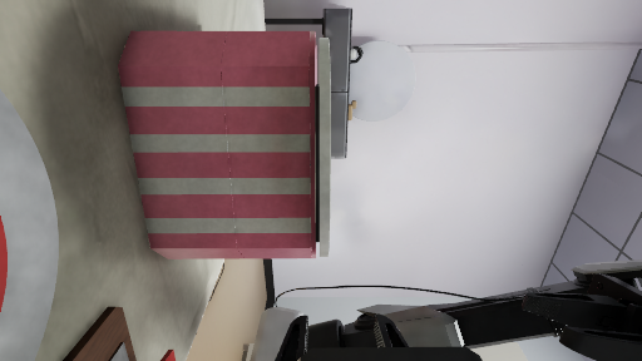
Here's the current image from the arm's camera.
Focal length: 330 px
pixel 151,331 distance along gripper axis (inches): 4.3
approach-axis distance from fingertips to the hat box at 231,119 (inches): 4.7
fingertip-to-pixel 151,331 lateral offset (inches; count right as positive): -6.2
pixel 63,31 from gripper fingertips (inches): 8.7
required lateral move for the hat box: left
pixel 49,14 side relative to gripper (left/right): left
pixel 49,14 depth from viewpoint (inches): 7.1
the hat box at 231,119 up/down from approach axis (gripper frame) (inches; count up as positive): 3.4
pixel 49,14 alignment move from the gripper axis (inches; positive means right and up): (-6.1, 5.8)
